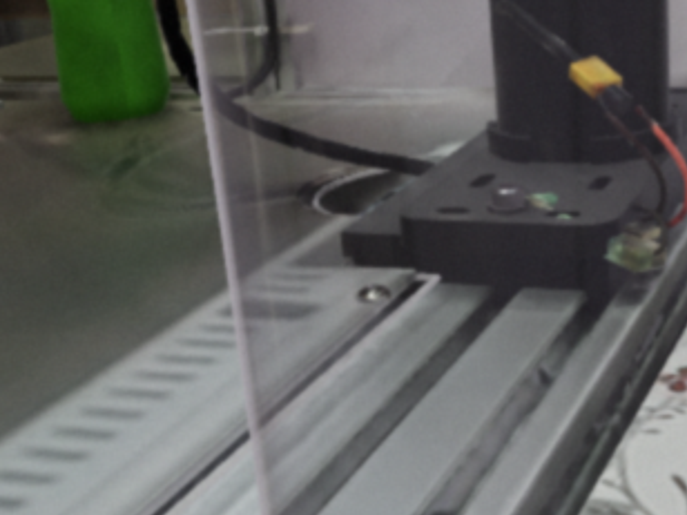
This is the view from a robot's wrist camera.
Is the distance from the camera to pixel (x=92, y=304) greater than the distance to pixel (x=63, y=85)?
No
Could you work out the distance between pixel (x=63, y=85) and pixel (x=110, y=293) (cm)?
Approx. 32.0 cm
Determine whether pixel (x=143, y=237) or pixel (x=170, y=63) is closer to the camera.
Pixel (x=143, y=237)
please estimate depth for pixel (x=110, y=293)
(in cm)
Approx. 39.9 cm
